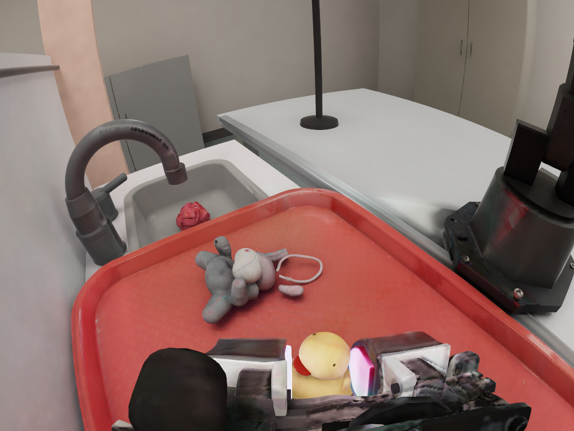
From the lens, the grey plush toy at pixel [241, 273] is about 7 inches away.
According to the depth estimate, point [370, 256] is 10 inches from the camera.
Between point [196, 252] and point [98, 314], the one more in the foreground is point [98, 314].
